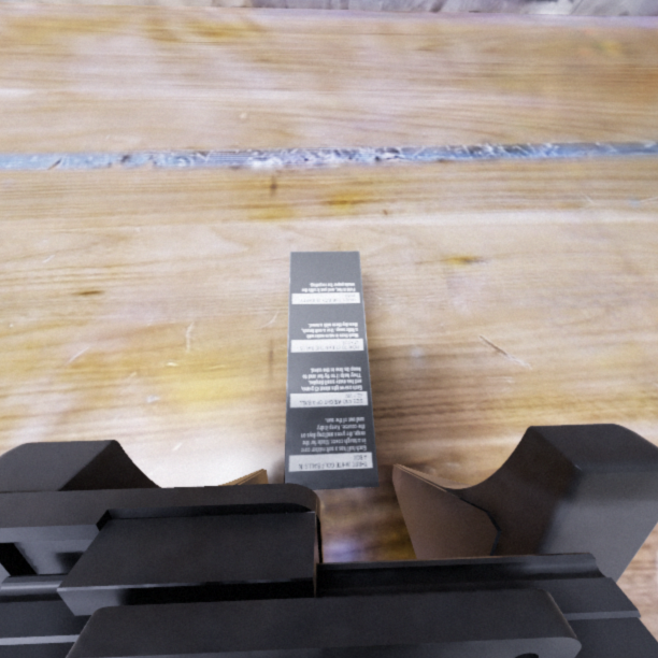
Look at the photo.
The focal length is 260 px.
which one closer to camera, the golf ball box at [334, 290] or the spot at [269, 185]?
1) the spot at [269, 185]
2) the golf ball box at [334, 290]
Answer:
2)
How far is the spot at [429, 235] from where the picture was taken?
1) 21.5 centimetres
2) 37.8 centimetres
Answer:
1)
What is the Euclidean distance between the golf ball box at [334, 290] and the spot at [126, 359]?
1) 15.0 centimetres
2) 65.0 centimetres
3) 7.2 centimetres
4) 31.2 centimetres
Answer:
1)
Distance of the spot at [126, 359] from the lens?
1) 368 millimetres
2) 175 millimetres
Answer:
2)
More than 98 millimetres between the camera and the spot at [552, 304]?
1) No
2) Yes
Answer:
2)
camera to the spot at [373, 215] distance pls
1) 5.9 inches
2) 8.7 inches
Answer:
2)
